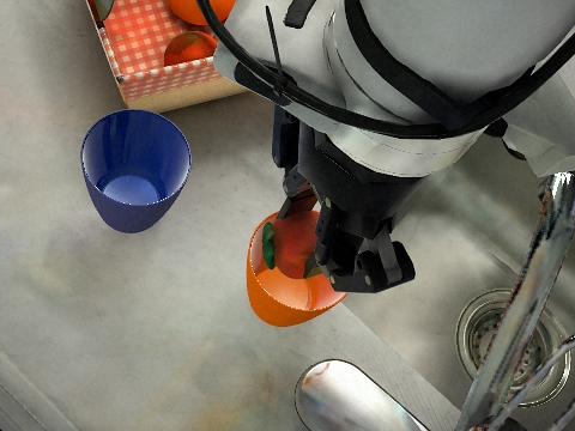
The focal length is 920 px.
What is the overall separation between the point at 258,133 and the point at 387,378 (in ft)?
0.73

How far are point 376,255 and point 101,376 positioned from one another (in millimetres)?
248

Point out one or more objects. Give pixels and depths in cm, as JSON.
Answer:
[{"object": "chrome faucet spout", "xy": [507, 340], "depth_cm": 61.1}, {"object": "chrome faucet handle", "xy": [501, 419], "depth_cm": 57.5}, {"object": "blue cup", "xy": [129, 155], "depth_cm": 69.1}]

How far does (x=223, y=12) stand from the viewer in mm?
765

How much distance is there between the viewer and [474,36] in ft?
1.08

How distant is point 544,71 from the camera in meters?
0.35

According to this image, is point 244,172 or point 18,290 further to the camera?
point 244,172

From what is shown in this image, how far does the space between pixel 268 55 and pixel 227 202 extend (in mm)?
325

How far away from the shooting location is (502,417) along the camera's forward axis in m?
0.57

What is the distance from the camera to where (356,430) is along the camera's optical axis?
2.135ft

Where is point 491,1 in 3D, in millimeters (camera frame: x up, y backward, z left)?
(73, -313, -70)

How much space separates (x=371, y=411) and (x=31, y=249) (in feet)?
0.90

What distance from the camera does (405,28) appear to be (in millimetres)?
342

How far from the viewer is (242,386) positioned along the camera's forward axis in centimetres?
66.2

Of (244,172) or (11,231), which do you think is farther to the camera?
(244,172)

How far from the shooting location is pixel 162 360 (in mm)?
657

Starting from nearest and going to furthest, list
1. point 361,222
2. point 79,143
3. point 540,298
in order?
point 361,222
point 540,298
point 79,143

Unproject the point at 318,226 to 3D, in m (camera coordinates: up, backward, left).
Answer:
(-0.007, -0.528, -0.018)
